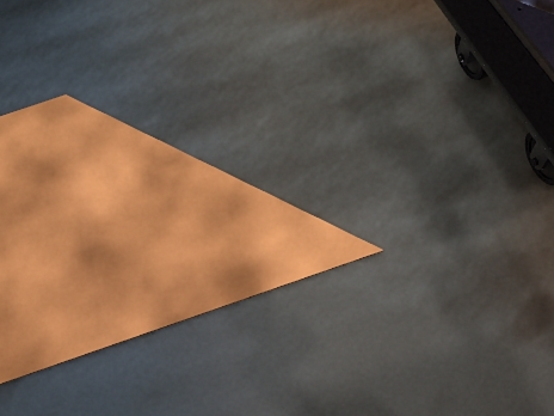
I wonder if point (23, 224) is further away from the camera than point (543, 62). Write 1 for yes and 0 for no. 1
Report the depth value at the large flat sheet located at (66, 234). In this image, the depth of the large flat sheet located at (66, 234) is roughly 5 feet.
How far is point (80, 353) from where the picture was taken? The distance between the camera and point (80, 353) comes out to 4 feet.
